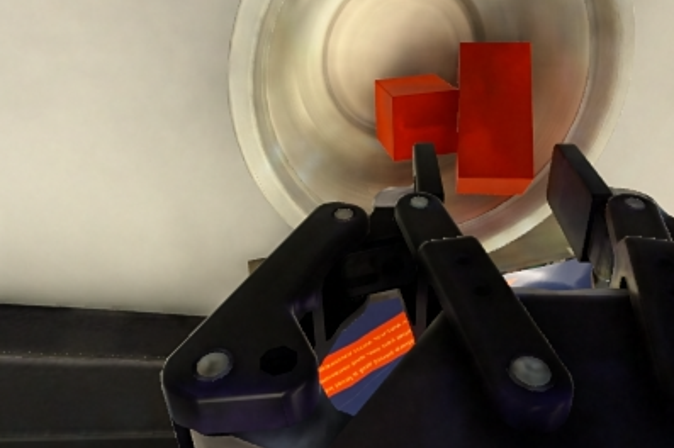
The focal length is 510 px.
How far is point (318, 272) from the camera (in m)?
0.102
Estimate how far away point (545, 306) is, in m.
0.094
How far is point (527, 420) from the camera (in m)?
0.069
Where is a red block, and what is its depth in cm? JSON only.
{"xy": [503, 80], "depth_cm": 20.7}
